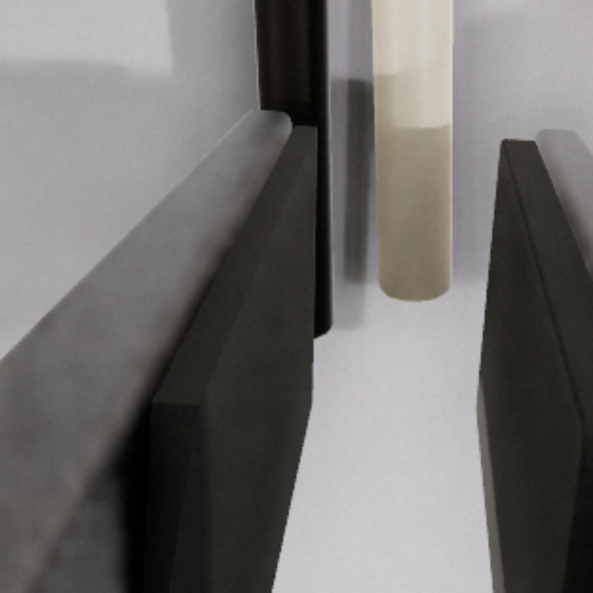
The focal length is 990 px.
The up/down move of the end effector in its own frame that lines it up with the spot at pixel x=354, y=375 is 0.9 in down.
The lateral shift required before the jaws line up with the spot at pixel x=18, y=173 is 1.7 in left.
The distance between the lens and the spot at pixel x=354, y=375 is 4.8 in.
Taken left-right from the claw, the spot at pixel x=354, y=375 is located 0.3 in left.
